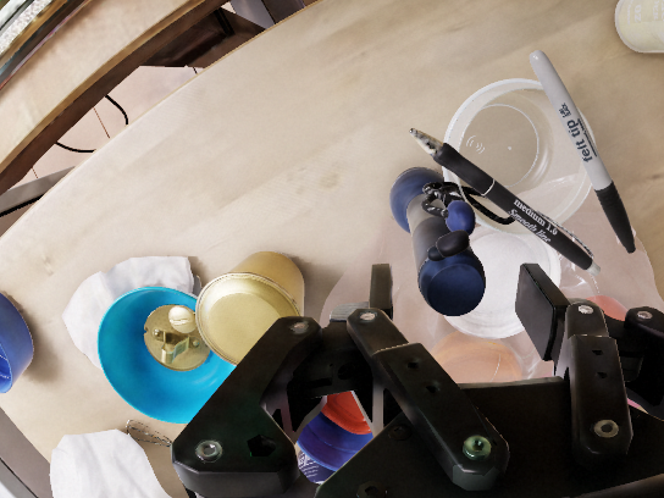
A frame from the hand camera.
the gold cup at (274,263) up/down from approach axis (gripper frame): Down 4 cm.
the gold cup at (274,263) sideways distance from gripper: Left 10 cm.
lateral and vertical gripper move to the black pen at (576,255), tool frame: Right 9 cm and down 2 cm.
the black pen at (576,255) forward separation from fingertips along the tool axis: 7 cm.
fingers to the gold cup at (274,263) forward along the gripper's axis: 12 cm.
